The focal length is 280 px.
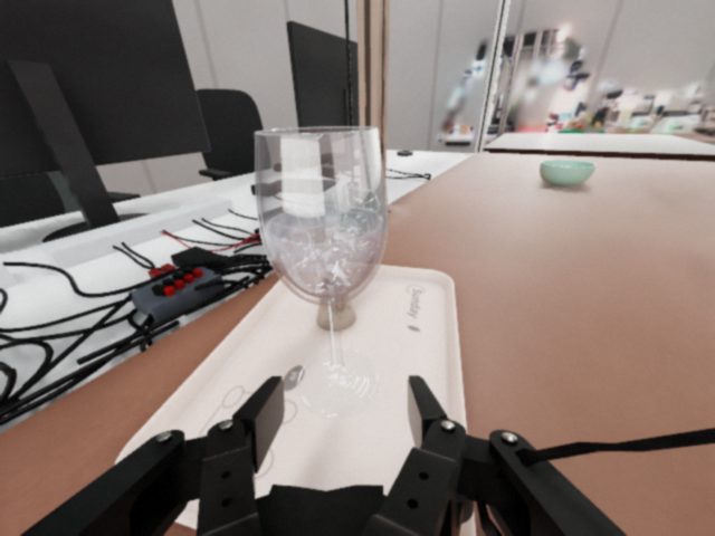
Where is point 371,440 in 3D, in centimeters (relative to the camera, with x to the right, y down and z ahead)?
(1.0, 12.2, 19.9)

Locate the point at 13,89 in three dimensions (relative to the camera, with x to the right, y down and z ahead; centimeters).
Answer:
(-57.3, -29.7, 46.8)

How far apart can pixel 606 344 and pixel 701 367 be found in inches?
2.66

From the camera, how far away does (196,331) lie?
0.31m

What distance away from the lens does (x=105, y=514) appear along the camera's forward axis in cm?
7.0

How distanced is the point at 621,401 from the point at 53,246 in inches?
30.02

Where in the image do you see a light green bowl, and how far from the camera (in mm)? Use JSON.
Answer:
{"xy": [553, 172], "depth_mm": 792}

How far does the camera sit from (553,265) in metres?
0.42

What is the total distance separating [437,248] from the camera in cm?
48.0

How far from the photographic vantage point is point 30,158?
0.50m

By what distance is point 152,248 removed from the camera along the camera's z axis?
0.53m

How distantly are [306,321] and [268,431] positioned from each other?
193 mm

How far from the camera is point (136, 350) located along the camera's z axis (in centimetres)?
29.6

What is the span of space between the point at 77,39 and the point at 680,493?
0.97 m

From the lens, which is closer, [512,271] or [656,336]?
[656,336]

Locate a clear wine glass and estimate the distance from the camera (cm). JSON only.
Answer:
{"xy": [326, 202], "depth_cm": 13.1}

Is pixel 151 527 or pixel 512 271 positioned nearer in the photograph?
pixel 151 527

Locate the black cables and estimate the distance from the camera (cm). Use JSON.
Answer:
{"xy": [113, 354], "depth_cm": 26.9}

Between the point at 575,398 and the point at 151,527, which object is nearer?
the point at 151,527

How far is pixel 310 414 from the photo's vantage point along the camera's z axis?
0.22m
